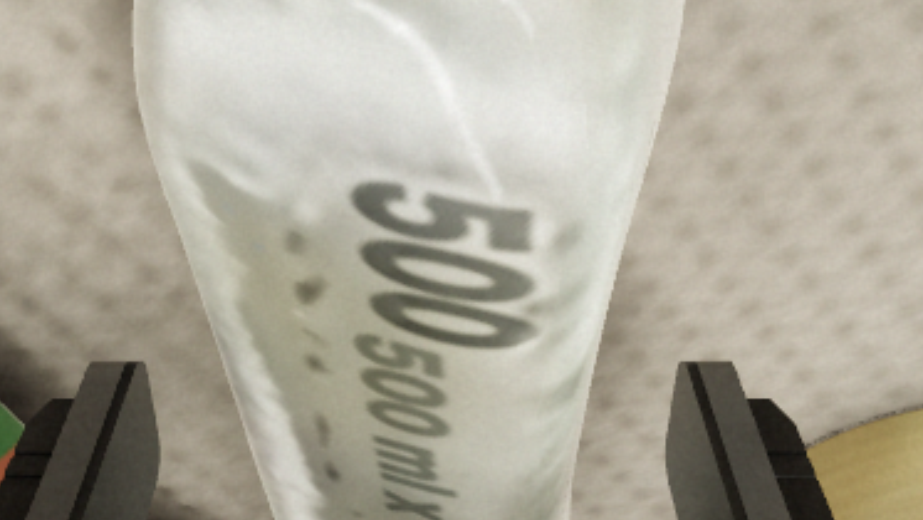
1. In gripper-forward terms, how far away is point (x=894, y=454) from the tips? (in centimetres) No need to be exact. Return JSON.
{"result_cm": 3}
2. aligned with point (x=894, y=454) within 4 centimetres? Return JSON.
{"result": false}
